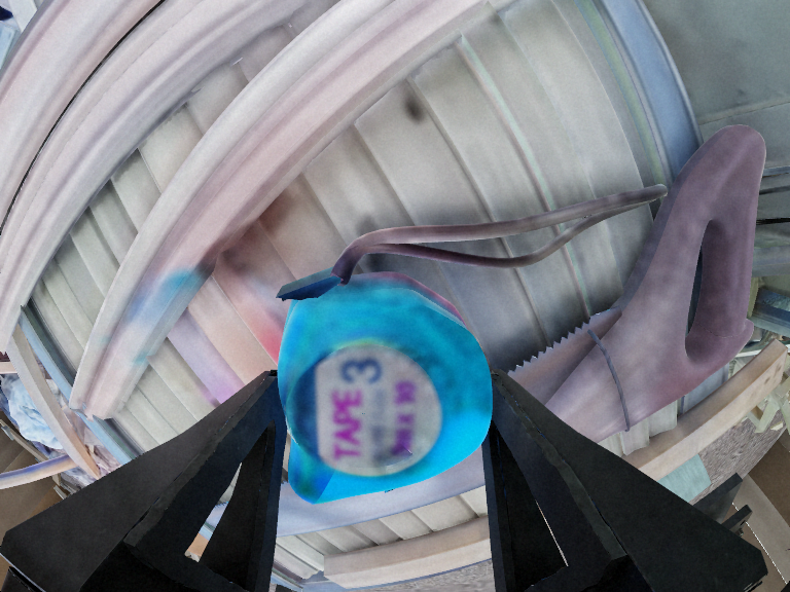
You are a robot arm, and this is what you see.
How much lateral travel brings the tool tip in line with the hand saw near [647, 341]?
A. right by 3.6 inches
B. left by 3.6 inches
Answer:
A. right by 3.6 inches
Where does the pinkish wood strip near [323, 100] sit laterally compared with the fingertips (inches)?
Answer:
left by 0.7 inches
Find the depth of the pinkish wood strip near [323, 100].
A. 1.9 inches
B. 3.4 inches
C. 5.9 inches
Answer:
B. 3.4 inches
